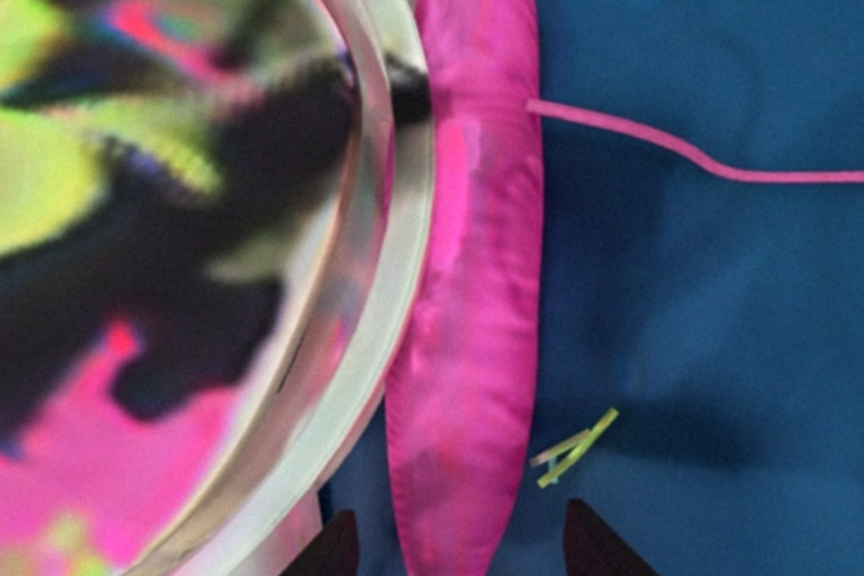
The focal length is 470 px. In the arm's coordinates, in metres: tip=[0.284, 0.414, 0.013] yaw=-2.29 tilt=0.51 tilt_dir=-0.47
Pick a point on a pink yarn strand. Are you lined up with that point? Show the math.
Pink yarn strand: pixel (605, 123)
Going straight down, the gripper lands at: (470, 497)
Offset right in the image ≈ 0.031 m
Offset up in the image ≈ 0.084 m
Image right, in the arm's axes = (cos(yaw), sin(yaw)) = (cos(-2.29), sin(-2.29)) = (-0.659, -0.752)
Image up, in the arm's axes = (-sin(yaw), cos(yaw)) = (0.752, -0.659)
Move = offset right × image right + offset up × image up = 0.031 × (-0.659, -0.752) + 0.084 × (0.752, -0.659) = (0.043, -0.079) m
Target = tip + move = (0.284, 0.414) + (0.043, -0.079) = (0.327, 0.335) m
Length of the move = √(0.043² + (-0.079)²) = 0.090 m
Lined up (within 0.02 m)? 0.090 ≥ 0.02, so no
